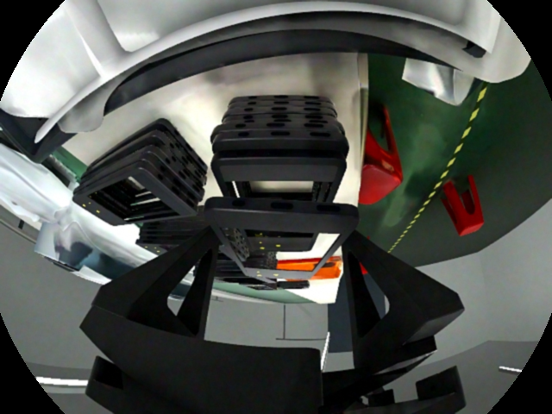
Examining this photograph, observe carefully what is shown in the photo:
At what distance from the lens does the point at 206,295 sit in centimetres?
9.7

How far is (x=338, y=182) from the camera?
11.7cm

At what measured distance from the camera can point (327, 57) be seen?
0.321 ft

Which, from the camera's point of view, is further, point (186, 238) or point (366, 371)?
point (186, 238)

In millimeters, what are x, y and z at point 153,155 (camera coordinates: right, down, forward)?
(-88, -37, 125)

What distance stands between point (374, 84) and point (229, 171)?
944 millimetres

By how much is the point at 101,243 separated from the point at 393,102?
4.022 feet

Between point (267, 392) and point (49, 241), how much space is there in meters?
0.619

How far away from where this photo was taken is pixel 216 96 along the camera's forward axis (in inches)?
4.89

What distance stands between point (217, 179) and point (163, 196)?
6.5 cm

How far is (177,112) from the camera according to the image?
0.438 feet

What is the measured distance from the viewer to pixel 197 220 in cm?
25.5

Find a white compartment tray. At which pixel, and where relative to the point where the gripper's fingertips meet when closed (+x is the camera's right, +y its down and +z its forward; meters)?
[107,57], offset (-0.082, -0.086, -0.065)

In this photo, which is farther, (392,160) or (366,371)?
(392,160)

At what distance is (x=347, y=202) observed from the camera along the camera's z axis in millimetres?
248

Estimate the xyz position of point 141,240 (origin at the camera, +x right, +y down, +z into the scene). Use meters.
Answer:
(-0.198, 0.049, 0.251)

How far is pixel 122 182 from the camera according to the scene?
20.1 cm
